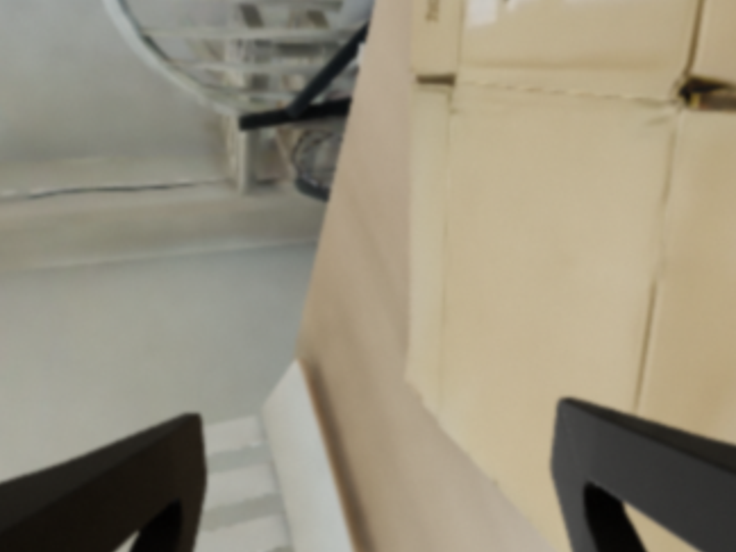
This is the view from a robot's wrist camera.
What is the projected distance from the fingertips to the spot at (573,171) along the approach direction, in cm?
14.7 cm forward.

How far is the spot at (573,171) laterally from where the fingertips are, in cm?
Roughly 7.9 cm to the right for the spot at (573,171).

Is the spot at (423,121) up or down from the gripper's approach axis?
For pointing at the spot at (423,121), the required vertical shift in the end effector's frame is up.

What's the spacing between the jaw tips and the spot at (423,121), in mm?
Looks like 270 mm.

